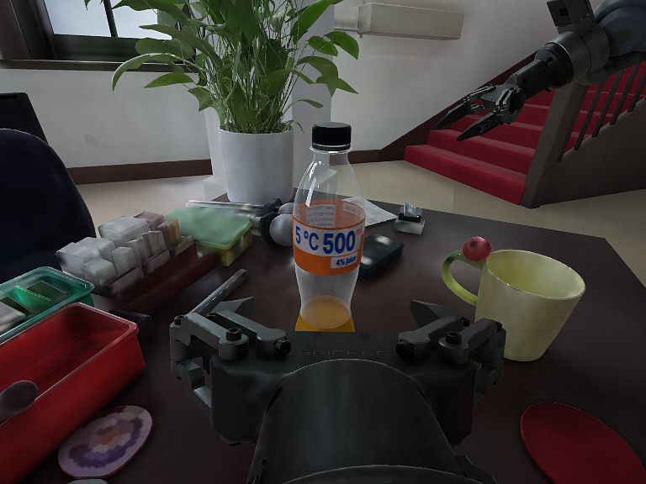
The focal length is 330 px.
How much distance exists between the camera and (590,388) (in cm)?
33.5

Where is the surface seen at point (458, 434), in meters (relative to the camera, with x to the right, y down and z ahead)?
(0.044, 0.063, 0.108)

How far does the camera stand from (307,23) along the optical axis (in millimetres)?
647

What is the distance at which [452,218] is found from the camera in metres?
0.703

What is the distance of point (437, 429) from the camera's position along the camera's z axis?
0.072 metres

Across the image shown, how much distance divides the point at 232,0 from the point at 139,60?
39.5 centimetres

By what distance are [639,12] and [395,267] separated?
1.590 ft

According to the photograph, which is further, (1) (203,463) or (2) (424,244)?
(2) (424,244)

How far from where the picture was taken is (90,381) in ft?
0.929

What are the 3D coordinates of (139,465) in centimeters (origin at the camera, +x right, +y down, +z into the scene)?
(-14.6, 17.8, 26.3)

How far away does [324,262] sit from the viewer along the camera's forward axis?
0.277 metres

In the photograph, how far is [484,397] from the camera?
5.43 inches

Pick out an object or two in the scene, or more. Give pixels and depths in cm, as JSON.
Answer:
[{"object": "white rectangular block", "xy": [96, 273], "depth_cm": 37.9}, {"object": "potted plant", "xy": [267, 171], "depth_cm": 68.0}, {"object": "pale yellow cup", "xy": [528, 323], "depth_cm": 33.1}, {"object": "clear bottle", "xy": [332, 228], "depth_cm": 26.2}, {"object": "purple round coaster", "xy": [85, 451], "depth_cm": 26.7}]

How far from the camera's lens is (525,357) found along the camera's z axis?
14.11 inches

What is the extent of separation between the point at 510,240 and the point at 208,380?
56.3 cm

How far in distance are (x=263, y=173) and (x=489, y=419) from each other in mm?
556

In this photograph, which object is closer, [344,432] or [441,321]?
[344,432]

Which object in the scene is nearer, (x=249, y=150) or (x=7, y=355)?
(x=7, y=355)
